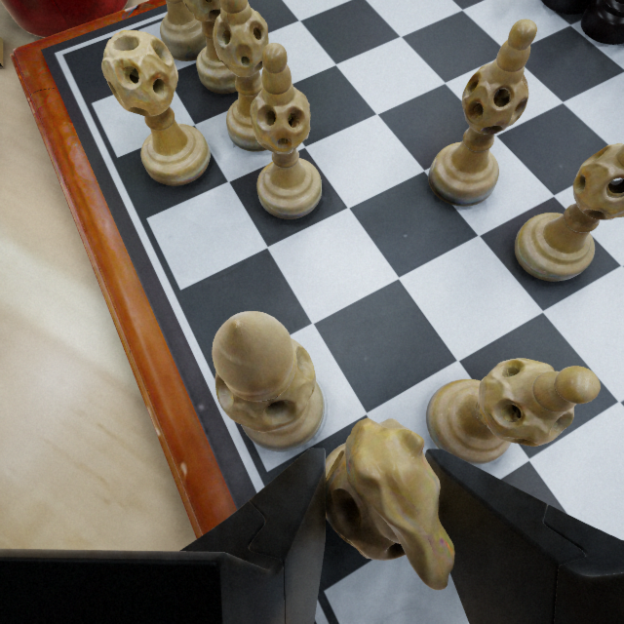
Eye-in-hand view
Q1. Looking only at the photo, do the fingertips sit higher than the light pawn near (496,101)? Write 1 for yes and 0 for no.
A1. 0.

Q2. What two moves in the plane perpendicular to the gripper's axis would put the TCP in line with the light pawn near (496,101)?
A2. The gripper should go 4.9 cm right and 10.8 cm up.

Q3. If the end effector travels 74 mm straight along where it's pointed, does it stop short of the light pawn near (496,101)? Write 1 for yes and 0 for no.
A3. 0

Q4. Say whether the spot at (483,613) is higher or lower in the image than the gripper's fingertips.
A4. In the image, the spot at (483,613) appears lower than the gripper's fingertips.

